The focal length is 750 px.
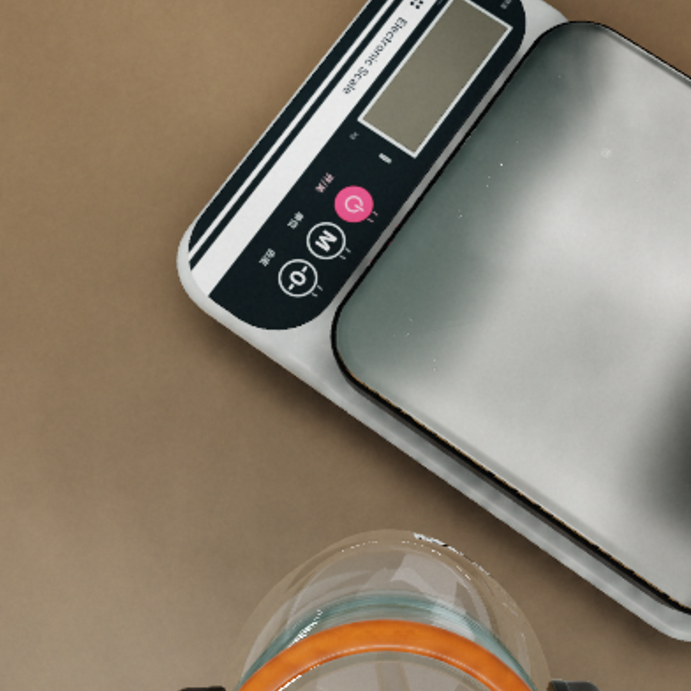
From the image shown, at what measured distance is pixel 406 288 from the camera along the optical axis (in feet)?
0.708

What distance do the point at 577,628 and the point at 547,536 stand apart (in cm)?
3.5

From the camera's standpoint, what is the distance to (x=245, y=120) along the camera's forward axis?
26.5 cm

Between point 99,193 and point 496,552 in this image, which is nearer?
point 496,552

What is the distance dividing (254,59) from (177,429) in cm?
13.1

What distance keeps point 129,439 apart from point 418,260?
109 mm

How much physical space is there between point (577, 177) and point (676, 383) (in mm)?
67

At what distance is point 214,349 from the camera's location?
0.815 ft

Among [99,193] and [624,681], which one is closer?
[624,681]

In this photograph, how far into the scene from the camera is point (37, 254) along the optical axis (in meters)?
0.260

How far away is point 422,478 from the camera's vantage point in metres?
0.234

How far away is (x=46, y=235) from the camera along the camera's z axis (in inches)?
10.28

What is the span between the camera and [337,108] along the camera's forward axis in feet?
0.781

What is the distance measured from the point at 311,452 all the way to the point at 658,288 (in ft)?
0.382

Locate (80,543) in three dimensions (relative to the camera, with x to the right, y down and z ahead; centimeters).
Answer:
(-8.2, 6.2, 23.8)

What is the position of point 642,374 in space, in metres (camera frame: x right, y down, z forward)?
(0.084, 0.008, 0.205)

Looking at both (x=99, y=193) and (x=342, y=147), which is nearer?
(x=342, y=147)

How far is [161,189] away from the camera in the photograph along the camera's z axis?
26.2cm

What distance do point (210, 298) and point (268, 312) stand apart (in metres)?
0.018

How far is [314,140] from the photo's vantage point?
0.236 meters

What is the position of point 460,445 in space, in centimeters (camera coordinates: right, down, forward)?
(3.2, 2.8, 20.5)
